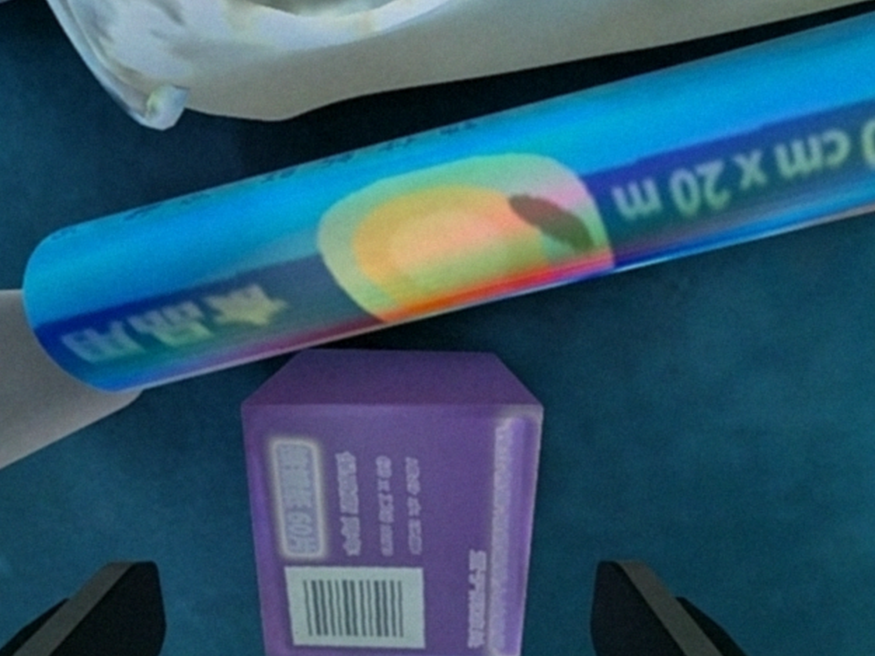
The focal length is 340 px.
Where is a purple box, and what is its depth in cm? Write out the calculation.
Location: (384, 468)
Opposite edges: (251, 504), (533, 504)
Apparent span = 533 - 251 = 282 px
Real span ≈ 6.5 cm
Distance = focal length × real span / apparent span = 340 × 6.5 / 282 = 7.8 cm
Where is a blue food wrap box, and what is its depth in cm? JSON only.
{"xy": [619, 209], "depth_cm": 6.8}
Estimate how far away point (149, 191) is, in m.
0.11
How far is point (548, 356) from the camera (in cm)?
11.8
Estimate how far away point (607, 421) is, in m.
0.12
